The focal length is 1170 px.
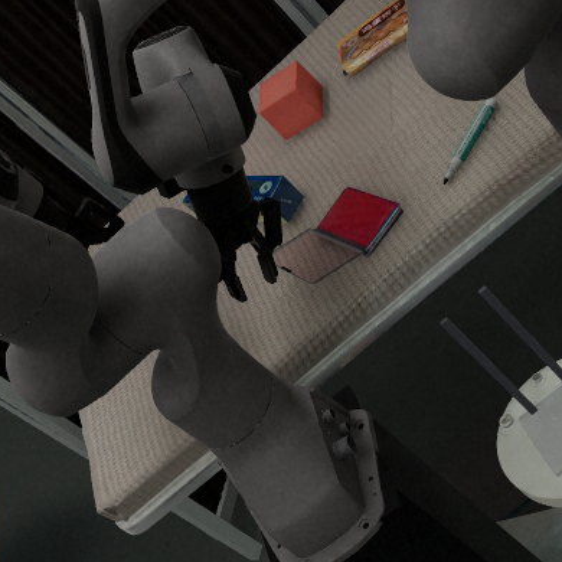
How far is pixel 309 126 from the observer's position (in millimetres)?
1786

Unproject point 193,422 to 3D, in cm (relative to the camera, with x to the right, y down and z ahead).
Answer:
(-9.2, 14.9, 122.0)

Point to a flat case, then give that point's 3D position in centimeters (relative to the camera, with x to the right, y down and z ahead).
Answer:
(327, 254), at (6.1, -3.4, 153.5)

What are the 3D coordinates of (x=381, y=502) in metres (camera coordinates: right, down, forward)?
(0.108, 0.238, 1.250)

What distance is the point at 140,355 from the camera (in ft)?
3.794

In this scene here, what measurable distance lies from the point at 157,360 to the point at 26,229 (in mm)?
320

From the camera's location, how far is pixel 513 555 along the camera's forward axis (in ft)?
5.191

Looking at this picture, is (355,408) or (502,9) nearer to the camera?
(502,9)

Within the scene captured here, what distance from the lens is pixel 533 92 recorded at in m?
1.142

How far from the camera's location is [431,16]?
3.323 ft

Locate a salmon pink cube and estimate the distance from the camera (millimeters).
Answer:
(284, 97), 1746 millimeters

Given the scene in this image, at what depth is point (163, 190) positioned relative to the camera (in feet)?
4.830

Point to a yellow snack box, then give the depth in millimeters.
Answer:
(384,36), 1751 millimeters

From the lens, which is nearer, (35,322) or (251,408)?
(35,322)

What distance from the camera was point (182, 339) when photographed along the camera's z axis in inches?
45.43

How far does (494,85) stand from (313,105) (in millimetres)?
753

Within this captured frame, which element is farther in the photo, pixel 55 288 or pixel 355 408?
pixel 355 408

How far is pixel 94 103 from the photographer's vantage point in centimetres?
123.5

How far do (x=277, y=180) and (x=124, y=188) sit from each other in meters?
0.421

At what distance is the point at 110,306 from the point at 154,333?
0.053 metres
